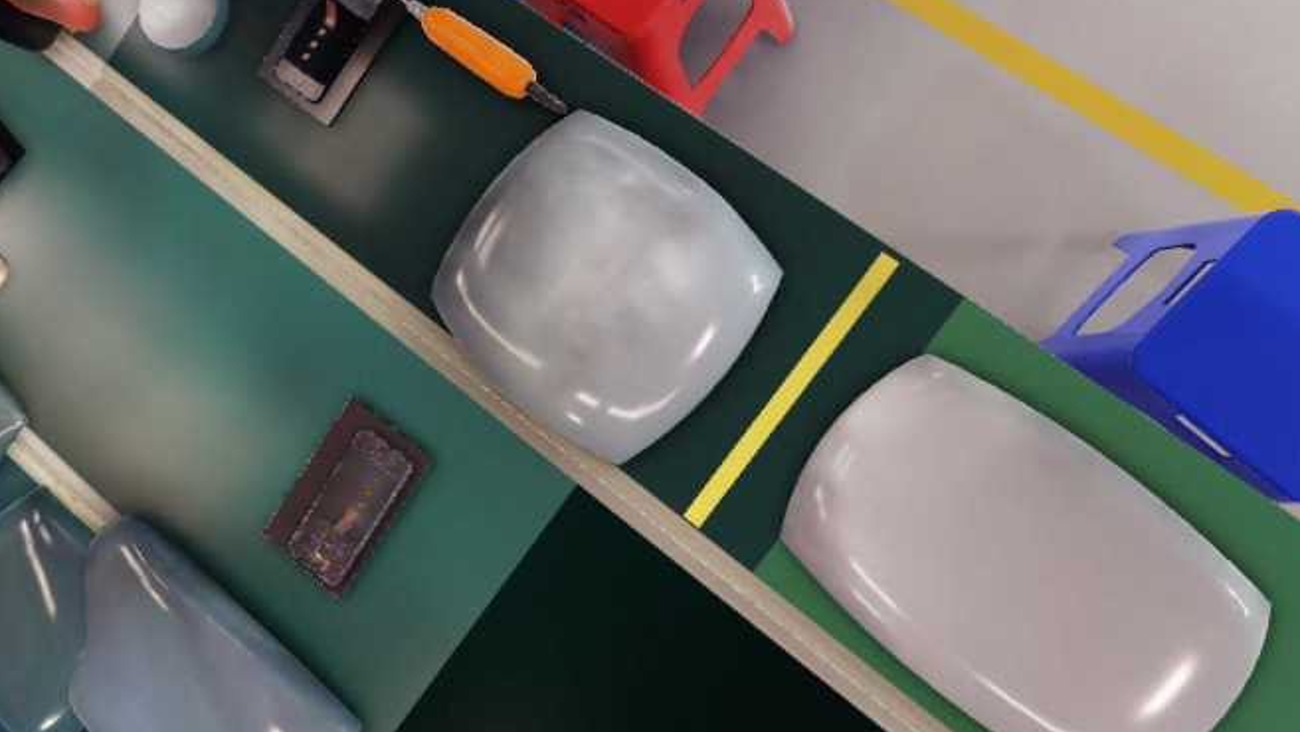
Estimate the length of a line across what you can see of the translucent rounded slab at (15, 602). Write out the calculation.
True span: about 27.9 cm
Opposite edges: (7, 729), (22, 494)
Apparent span = sqrt((22 - 7)^2 + (729 - 494)^2) = 235 px
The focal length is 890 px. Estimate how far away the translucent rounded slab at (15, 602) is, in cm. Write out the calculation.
Depth = focal length * true span / apparent span = 890 * 27.9 / 235 = 105.7 cm
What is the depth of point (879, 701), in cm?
88.3
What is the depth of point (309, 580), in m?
1.030
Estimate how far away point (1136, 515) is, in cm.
80.0
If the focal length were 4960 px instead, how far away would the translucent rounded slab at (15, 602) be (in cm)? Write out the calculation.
Depth = focal length * true span / apparent span = 4960 * 27.9 / 235 = 588.9 cm
